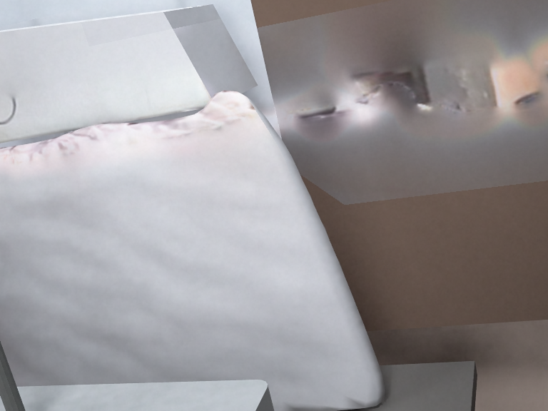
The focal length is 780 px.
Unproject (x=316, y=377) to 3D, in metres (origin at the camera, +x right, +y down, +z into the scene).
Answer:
(0.046, 0.185, 0.847)

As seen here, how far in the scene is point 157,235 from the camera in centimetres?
82.6

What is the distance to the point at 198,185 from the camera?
796 millimetres

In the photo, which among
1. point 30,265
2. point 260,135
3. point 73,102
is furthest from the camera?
point 30,265

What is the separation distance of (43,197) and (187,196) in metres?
0.165

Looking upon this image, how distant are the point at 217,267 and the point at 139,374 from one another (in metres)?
0.178

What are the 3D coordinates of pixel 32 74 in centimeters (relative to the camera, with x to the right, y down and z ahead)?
(-25.8, -14.0, 83.9)

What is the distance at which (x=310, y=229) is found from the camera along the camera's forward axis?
0.800 m

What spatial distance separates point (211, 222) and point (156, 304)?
0.399 ft

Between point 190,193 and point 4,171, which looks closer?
point 190,193

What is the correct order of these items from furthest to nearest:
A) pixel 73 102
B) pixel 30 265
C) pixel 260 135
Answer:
pixel 30 265, pixel 73 102, pixel 260 135

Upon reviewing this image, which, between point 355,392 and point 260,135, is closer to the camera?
point 260,135

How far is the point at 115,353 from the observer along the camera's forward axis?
0.900 meters

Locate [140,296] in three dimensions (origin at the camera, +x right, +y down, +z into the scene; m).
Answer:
(-0.146, 0.100, 0.859)

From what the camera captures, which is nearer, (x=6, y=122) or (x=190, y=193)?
(x=190, y=193)

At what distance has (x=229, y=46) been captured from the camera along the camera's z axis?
0.899m

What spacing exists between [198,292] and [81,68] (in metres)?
0.266

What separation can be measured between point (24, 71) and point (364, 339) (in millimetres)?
463

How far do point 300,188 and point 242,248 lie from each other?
88mm

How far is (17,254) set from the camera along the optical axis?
2.913ft

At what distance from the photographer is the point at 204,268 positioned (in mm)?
827

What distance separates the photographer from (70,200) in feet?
2.748

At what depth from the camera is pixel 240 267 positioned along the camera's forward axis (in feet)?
2.686
